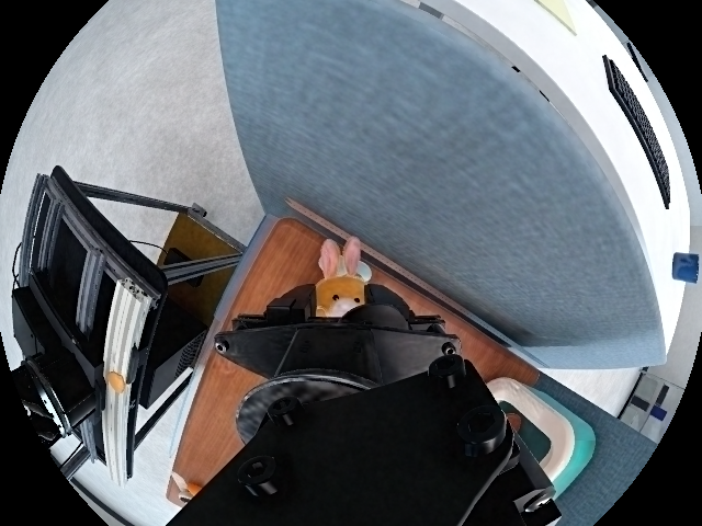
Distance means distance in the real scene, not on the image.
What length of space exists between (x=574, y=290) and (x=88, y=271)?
0.47 metres

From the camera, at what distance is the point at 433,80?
70mm

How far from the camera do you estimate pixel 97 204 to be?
715mm

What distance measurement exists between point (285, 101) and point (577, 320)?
0.31 m

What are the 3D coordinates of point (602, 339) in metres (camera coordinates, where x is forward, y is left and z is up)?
(0.169, -0.294, -0.089)

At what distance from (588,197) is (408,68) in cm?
9.8

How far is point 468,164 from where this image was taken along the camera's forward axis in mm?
101

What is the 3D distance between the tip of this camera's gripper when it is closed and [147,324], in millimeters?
236

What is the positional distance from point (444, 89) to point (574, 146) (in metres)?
0.06

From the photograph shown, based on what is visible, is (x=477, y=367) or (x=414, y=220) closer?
(x=414, y=220)

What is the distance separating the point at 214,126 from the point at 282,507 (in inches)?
42.60

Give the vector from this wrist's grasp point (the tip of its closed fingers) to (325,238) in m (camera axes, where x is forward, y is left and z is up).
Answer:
(0.061, 0.016, 0.045)

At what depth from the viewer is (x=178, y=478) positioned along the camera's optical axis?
21.4cm

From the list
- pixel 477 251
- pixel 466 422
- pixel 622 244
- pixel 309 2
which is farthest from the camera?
pixel 477 251

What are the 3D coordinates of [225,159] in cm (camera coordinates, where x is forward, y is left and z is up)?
(78.8, 47.3, 39.0)

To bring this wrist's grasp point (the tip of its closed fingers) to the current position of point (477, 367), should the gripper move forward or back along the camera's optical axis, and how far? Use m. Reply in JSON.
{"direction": "forward", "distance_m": 0.087}

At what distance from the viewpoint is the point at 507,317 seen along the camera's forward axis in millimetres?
246

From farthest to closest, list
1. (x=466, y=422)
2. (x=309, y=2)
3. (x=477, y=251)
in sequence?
1. (x=477, y=251)
2. (x=309, y=2)
3. (x=466, y=422)

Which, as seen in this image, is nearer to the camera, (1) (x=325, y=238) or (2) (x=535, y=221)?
(2) (x=535, y=221)

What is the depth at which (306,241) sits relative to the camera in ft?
0.68

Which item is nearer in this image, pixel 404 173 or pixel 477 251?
pixel 404 173

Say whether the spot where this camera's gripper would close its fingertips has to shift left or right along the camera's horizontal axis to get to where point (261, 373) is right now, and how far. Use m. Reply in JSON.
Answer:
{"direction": "left", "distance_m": 0.031}

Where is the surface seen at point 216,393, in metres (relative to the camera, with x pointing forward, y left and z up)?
(0.210, 0.144, -0.140)

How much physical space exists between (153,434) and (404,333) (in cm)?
168.8

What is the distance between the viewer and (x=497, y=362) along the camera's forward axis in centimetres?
24.2

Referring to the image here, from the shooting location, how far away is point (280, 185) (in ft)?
0.71

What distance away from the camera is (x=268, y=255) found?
0.672 feet
